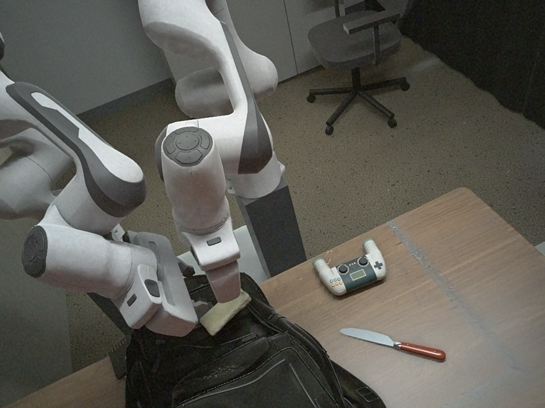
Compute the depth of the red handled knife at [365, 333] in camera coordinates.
100.0 cm
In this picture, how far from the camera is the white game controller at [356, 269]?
107.0 cm
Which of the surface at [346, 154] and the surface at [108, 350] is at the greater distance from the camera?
the surface at [346, 154]
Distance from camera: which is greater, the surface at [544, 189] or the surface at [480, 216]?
the surface at [544, 189]
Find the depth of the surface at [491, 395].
87.3 cm
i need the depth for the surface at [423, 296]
103.5 cm
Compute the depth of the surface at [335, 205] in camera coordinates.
240.8 cm
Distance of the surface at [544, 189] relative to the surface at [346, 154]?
99.6 cm
